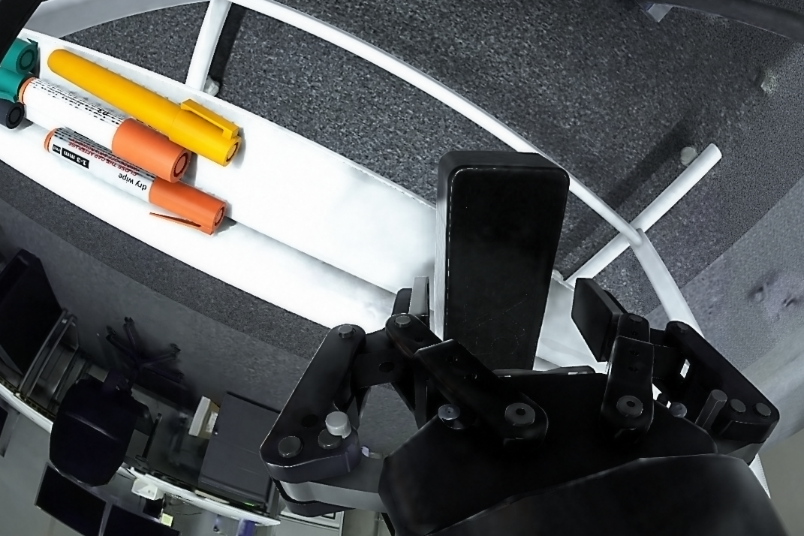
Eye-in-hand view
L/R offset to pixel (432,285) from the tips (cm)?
3.3 to the left
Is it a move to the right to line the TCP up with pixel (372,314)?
no
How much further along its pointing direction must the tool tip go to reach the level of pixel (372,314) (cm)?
2.3
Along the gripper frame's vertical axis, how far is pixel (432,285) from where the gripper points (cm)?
1.4 down
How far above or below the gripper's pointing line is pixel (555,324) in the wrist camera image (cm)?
4.6 down
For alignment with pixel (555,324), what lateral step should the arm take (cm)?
4.7 to the right
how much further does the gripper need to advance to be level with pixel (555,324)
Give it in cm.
4.6
